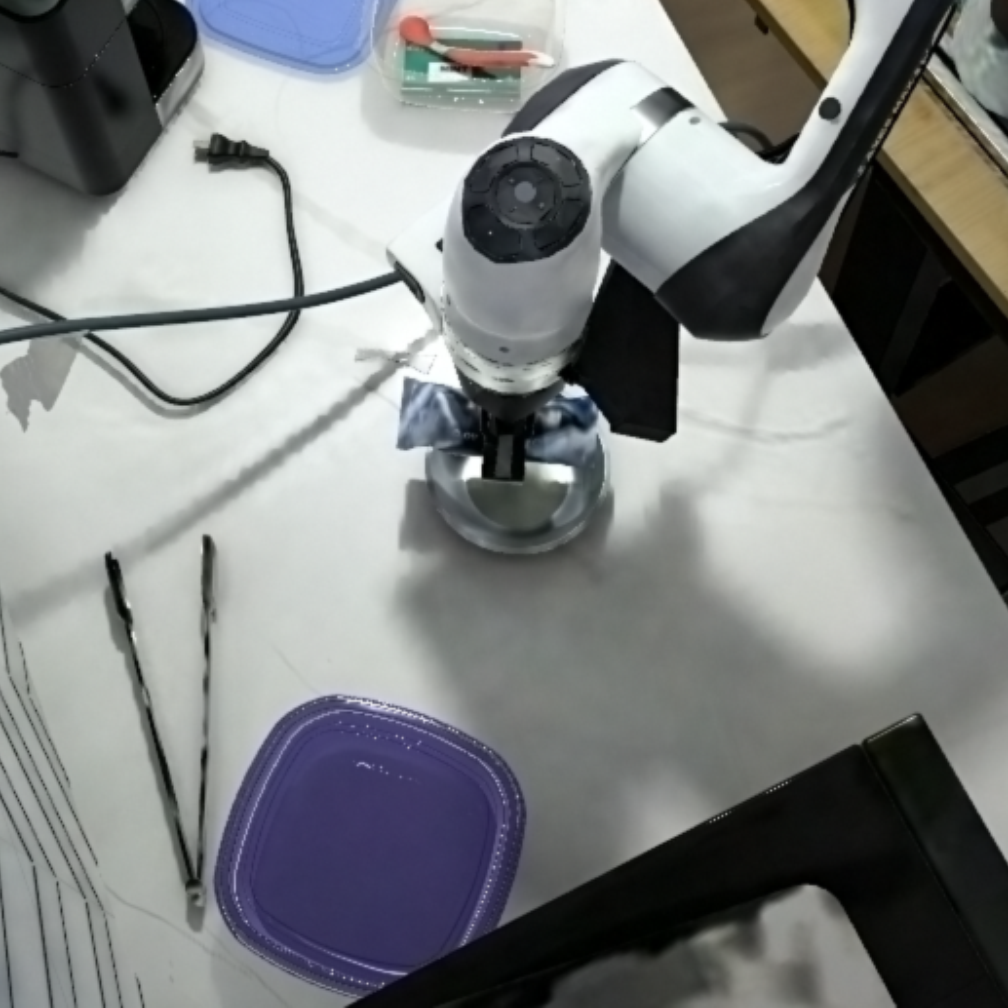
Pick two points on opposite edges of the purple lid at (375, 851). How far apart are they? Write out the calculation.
True size ≈ 18.2 cm
Opposite edges: (232, 804), (508, 896)
Size in pixels = sqrt((508 - 232)^2 + (896 - 804)^2) = 291 px
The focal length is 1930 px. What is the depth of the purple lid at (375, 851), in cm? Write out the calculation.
Distance from the camera = focal length * true size / size in pixels = 1930 * 18.2 / 291 = 120.7 cm
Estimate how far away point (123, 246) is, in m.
1.462
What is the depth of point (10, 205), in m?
1.476
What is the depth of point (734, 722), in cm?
131.0
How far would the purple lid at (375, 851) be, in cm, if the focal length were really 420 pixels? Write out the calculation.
Distance from the camera = focal length * true size / size in pixels = 420 * 18.2 / 291 = 26.3 cm
